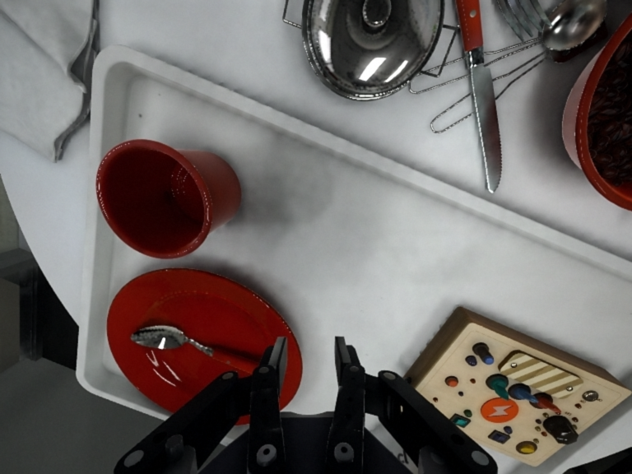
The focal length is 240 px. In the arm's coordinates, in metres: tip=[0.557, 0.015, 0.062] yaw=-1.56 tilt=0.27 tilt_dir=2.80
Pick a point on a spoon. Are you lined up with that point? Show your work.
Spoon: pixel (173, 334)
Going straight down, the gripper lands at: (321, 278)
Error right in the image ≈ -0.199 m
Error up in the image ≈ -0.095 m
Image right, in the arm's axes = (cos(yaw), sin(yaw)) = (cos(-1.56), sin(-1.56)) = (0.011, -1.000)
Image up, in the arm's axes = (-sin(yaw), cos(yaw)) = (1.000, 0.011)
Move = error right × image right + error up × image up = -0.199 × (0.011, -1.000) + (-0.095) × (1.000, 0.011) = (-0.097, 0.198) m
Target = tip + move = (0.557, 0.015) + (-0.097, 0.198) = (0.460, 0.213) m
Distance to move = √((-0.097)² + 0.198²) = 0.220 m
Lined up (within 0.02 m)? 0.220 ≥ 0.02, so no
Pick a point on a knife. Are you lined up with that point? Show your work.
Knife: pixel (482, 90)
Going straight down, the gripper lands at: (321, 278)
Error right in the image ≈ 0.136 m
Error up in the image ≈ 0.188 m
Image right, in the arm's axes = (cos(yaw), sin(yaw)) = (cos(-1.56), sin(-1.56)) = (0.011, -1.000)
Image up, in the arm's axes = (-sin(yaw), cos(yaw)) = (1.000, 0.011)
Move = error right × image right + error up × image up = 0.136 × (0.011, -1.000) + 0.188 × (1.000, 0.011) = (0.189, -0.134) m
Target = tip + move = (0.557, 0.015) + (0.189, -0.134) = (0.746, -0.119) m
Distance to move = √(0.189² + (-0.134)²) = 0.232 m
Lined up (within 0.02 m)? 0.232 ≥ 0.02, so no
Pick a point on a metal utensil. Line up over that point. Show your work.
Metal utensil: pixel (566, 16)
Going straight down, the gripper lands at: (321, 278)
Error right in the image ≈ 0.185 m
Error up in the image ≈ 0.236 m
Image right, in the arm's axes = (cos(yaw), sin(yaw)) = (cos(-1.56), sin(-1.56)) = (0.011, -1.000)
Image up, in the arm's axes = (-sin(yaw), cos(yaw)) = (1.000, 0.011)
Move = error right × image right + error up × image up = 0.185 × (0.011, -1.000) + 0.236 × (1.000, 0.011) = (0.238, -0.182) m
Target = tip + move = (0.557, 0.015) + (0.238, -0.182) = (0.795, -0.167) m
Distance to move = √(0.238² + (-0.182)²) = 0.300 m
Lined up already (within 0.02 m)? 0.300 ≥ 0.02, so no
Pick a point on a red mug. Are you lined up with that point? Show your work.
Red mug: pixel (180, 196)
Going straight down, the gripper lands at: (321, 278)
Error right in the image ≈ -0.153 m
Error up in the image ≈ 0.092 m
Image right, in the arm's axes = (cos(yaw), sin(yaw)) = (cos(-1.56), sin(-1.56)) = (0.011, -1.000)
Image up, in the arm's axes = (-sin(yaw), cos(yaw)) = (1.000, 0.011)
Move = error right × image right + error up × image up = -0.153 × (0.011, -1.000) + 0.092 × (1.000, 0.011) = (0.090, 0.154) m
Target = tip + move = (0.557, 0.015) + (0.090, 0.154) = (0.647, 0.169) m
Distance to move = √(0.090² + 0.154²) = 0.178 m
Lined up (within 0.02 m)? 0.178 ≥ 0.02, so no
